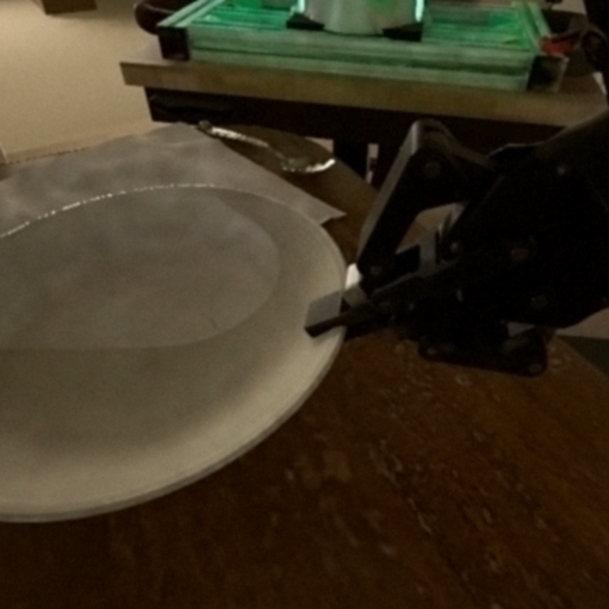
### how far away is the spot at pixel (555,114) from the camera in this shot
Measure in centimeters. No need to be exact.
About 55cm.

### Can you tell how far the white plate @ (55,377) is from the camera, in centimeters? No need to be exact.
Maybe 24cm.

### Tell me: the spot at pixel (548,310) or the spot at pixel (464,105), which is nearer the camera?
I'd say the spot at pixel (548,310).

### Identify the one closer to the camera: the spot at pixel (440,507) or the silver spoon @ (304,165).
The spot at pixel (440,507) sits closer.

